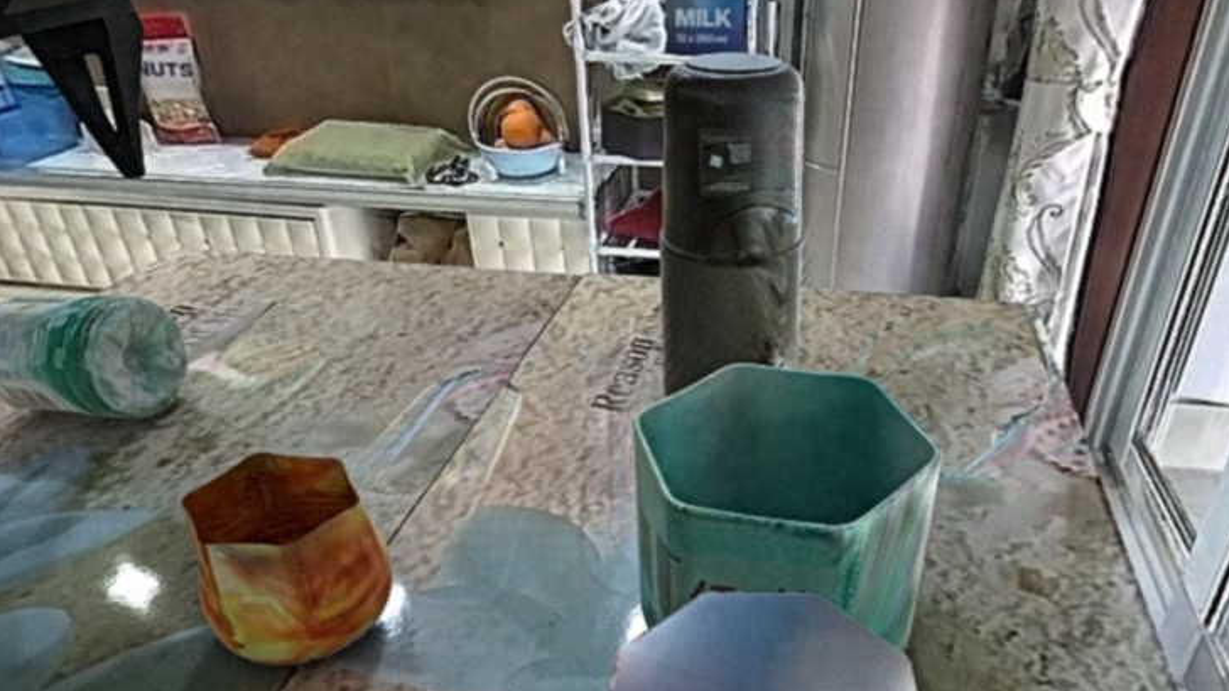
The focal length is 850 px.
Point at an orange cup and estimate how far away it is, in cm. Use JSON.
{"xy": [279, 595], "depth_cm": 30.7}
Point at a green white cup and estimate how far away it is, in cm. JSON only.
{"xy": [71, 362], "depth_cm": 43.2}
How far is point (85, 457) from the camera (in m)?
0.442
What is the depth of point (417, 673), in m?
0.326
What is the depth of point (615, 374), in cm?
52.0
